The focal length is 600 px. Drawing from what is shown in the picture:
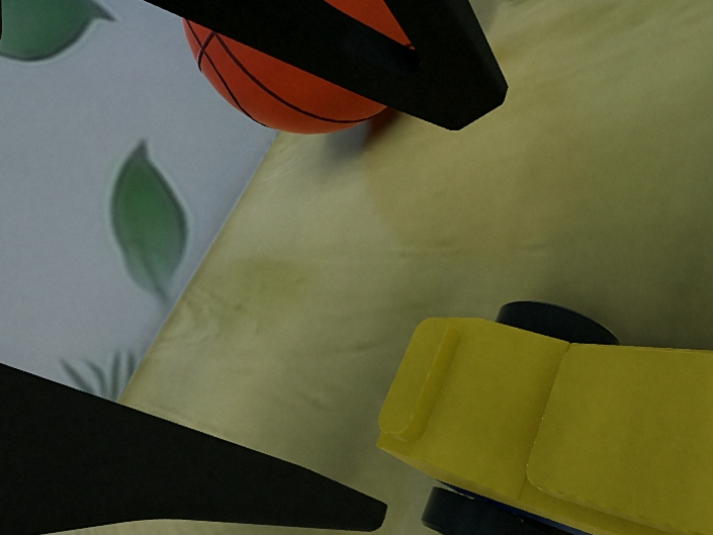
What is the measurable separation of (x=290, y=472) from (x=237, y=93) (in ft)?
0.84

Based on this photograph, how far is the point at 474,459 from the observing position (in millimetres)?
110

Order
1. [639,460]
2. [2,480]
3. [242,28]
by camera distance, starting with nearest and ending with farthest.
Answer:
[2,480], [639,460], [242,28]

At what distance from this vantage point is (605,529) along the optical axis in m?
0.09

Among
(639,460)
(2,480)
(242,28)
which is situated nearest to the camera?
(2,480)

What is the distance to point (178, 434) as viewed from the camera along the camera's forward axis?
2.07 inches

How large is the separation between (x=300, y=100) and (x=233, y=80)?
0.03 meters

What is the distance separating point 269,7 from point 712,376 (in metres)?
0.09

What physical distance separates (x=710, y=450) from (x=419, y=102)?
2.79 inches

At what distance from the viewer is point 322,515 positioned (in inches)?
2.60

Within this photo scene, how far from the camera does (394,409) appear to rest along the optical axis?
12.0 centimetres

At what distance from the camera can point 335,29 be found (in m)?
0.10

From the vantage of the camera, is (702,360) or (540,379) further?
(540,379)

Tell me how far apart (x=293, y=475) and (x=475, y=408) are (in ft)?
0.20

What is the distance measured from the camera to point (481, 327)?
0.12m

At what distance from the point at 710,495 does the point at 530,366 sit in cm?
4.0

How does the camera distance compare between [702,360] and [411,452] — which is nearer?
[702,360]

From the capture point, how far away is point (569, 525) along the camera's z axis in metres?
0.10

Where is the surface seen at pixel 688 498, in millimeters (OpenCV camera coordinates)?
(44, 31, 81)

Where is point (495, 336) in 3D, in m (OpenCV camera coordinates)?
(0.028, 0.014, 0.120)

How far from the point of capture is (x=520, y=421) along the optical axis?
4.35 inches

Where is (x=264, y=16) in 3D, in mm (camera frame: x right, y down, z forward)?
(-16, -44, 104)

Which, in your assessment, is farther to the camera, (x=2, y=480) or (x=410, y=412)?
(x=410, y=412)
